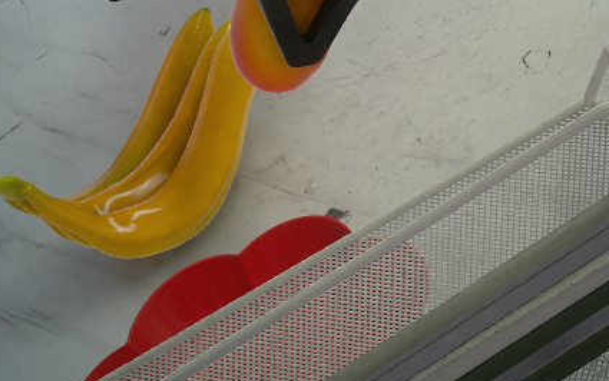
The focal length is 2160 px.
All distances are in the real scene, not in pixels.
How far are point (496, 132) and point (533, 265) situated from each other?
67.6cm

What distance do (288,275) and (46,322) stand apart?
645mm

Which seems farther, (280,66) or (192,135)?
(192,135)

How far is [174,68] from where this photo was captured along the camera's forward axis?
4.818 feet

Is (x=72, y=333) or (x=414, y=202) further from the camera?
(x=72, y=333)

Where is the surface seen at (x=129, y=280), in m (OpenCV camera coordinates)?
(-0.116, 0.059, 1.437)

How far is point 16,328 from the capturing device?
1.466 m

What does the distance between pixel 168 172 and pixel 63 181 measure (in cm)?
14.1

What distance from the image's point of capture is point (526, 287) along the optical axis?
67.6 cm

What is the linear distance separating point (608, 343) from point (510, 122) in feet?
2.218

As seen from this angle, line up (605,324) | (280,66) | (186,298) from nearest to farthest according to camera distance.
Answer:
1. (605,324)
2. (280,66)
3. (186,298)

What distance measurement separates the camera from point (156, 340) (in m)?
1.322

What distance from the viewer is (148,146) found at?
1465mm

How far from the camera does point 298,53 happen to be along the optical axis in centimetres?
93.6

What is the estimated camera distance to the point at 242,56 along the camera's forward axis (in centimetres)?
95.4

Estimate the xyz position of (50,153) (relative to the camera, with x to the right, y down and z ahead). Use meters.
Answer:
(-0.185, -0.027, 1.578)

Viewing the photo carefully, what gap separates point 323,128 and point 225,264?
0.155 meters

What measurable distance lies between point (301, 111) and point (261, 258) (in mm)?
175

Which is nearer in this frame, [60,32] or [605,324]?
[605,324]

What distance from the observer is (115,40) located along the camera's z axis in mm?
1631

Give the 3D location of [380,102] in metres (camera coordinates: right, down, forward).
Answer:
(0.050, -0.058, 1.421)

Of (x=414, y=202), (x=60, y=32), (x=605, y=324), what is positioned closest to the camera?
(x=605, y=324)

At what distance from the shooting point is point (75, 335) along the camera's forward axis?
1.429 m
